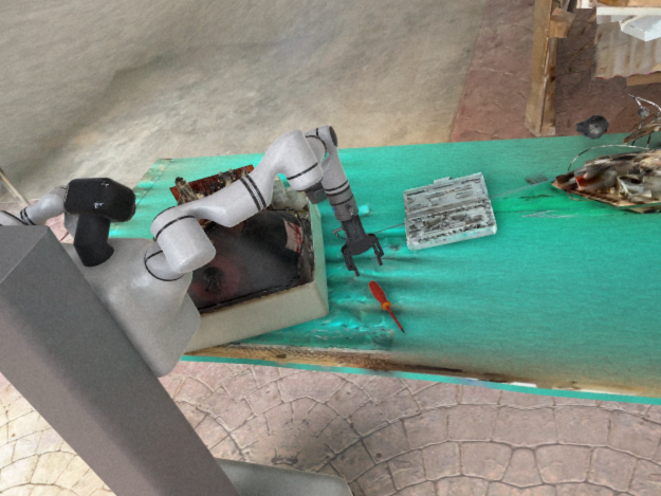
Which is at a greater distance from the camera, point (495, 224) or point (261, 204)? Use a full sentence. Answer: Between point (495, 224) and point (261, 204), the more distant from the lens is point (495, 224).
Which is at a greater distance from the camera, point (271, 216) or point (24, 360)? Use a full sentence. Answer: Between point (271, 216) and point (24, 360), the more distant from the lens is point (271, 216).
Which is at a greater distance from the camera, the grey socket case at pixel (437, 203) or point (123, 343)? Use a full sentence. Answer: Between the grey socket case at pixel (437, 203) and point (123, 343), the more distant from the lens is the grey socket case at pixel (437, 203).
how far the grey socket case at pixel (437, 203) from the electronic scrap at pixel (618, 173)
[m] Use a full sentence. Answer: Going straight from the grey socket case at pixel (437, 203) to the electronic scrap at pixel (618, 173) covers 0.48 meters.
